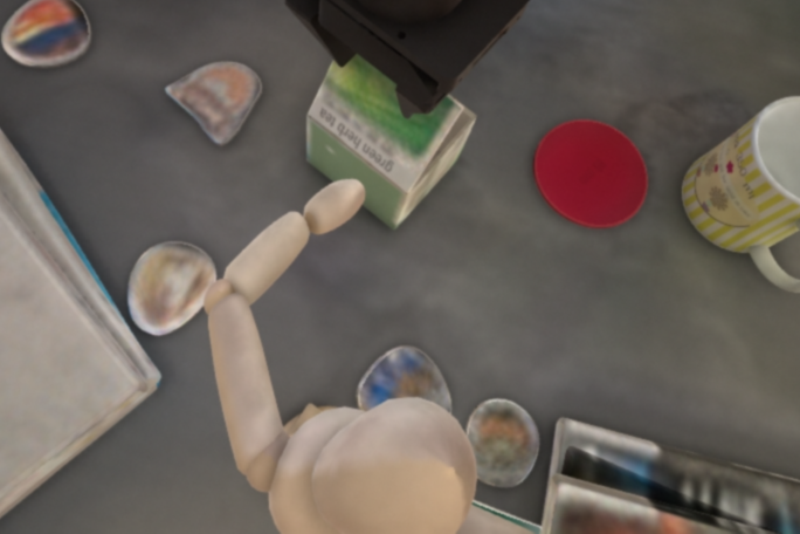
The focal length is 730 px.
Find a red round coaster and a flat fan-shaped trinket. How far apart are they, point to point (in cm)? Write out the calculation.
Red round coaster: at (580, 151), depth: about 55.8 cm
Flat fan-shaped trinket: at (209, 95), depth: about 55.3 cm
Offset across the image: about 28.5 cm
Depth offset = 55.8 - 55.3 = 0.5 cm
Total distance = sqrt(offset across the image^2 + depth offset^2) = sqrt(28.5^2 + 0.5^2) = 28.5 cm
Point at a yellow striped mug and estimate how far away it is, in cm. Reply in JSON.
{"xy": [756, 186], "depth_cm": 47.1}
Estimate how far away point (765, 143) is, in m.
0.537
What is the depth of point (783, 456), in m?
0.492
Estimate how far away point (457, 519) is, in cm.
16.7
